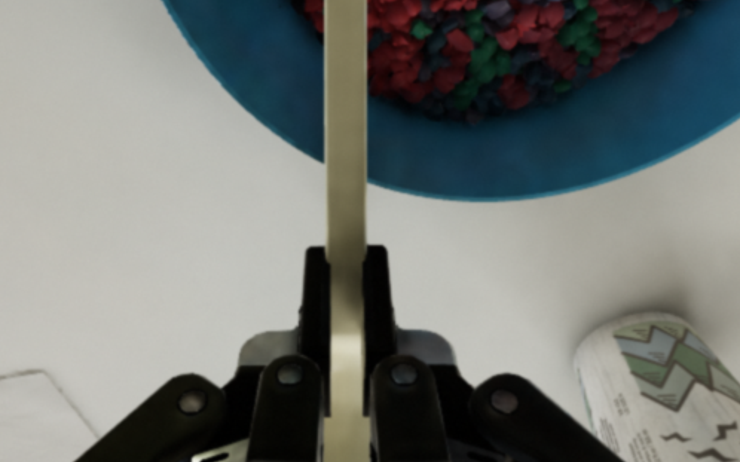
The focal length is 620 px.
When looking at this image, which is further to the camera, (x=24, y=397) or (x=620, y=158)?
(x=24, y=397)

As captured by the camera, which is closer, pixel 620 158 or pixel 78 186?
pixel 620 158

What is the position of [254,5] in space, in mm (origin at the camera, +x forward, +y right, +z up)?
(161, -31, 60)

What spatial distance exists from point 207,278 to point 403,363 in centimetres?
17.3

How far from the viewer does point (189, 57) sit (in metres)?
0.213

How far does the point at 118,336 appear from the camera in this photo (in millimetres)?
296

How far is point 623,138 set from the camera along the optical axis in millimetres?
175

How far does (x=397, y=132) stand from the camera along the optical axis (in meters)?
0.179

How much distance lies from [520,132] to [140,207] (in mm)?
156

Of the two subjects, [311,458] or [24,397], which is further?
[24,397]

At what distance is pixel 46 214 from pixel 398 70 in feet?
0.543

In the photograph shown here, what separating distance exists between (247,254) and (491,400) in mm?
172

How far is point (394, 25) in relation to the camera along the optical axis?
0.171 metres

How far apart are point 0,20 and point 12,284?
12.5 centimetres

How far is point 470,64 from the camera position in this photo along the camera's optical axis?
175 millimetres

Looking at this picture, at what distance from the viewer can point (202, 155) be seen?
238 millimetres

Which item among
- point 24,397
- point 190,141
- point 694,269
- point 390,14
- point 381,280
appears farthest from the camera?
point 24,397

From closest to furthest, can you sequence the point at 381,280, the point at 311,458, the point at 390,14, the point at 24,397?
the point at 311,458 < the point at 381,280 < the point at 390,14 < the point at 24,397

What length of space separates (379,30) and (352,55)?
0.174 ft

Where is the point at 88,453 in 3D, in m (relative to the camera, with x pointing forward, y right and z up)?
(0.106, -0.048, -0.038)

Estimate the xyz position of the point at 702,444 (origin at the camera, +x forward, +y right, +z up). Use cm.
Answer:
(24.1, 12.4, -7.9)

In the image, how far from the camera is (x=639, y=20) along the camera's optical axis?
17.4 cm

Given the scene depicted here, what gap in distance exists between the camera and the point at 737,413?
0.826 ft
